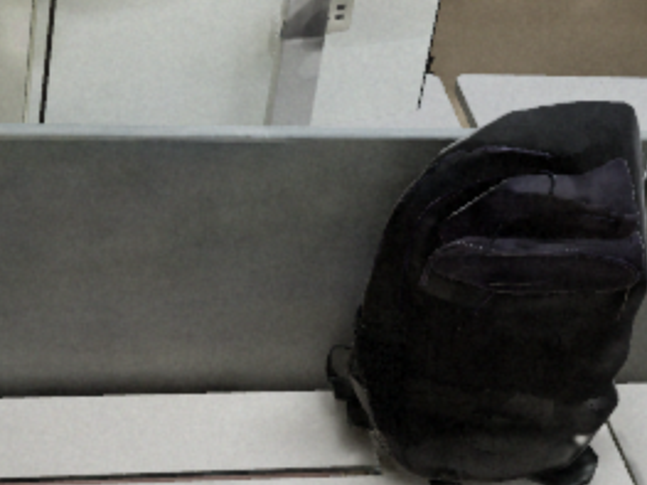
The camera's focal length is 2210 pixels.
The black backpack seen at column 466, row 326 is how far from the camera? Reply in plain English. I'd say 2.83 m.
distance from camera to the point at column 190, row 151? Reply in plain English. Estimated at 2.74 m.
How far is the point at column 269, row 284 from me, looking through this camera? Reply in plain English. Roughly 2.89 m from the viewpoint.
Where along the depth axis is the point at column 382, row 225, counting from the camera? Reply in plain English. Its depth is about 2.87 m.
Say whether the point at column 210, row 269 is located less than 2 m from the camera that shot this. No
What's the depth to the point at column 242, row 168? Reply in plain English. 2.77 m.
